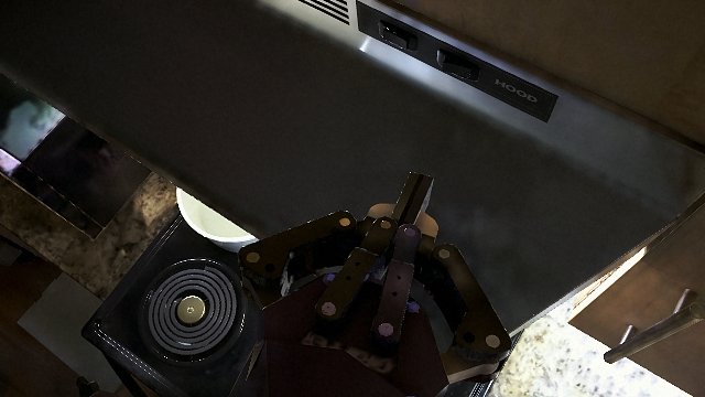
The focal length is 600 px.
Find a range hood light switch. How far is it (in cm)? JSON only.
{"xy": [462, 71], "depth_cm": 38.5}
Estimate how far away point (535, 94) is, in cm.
36.5
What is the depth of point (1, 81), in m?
1.166
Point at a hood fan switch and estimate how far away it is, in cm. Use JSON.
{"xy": [392, 38], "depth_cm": 39.8}
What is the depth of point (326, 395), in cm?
20.5
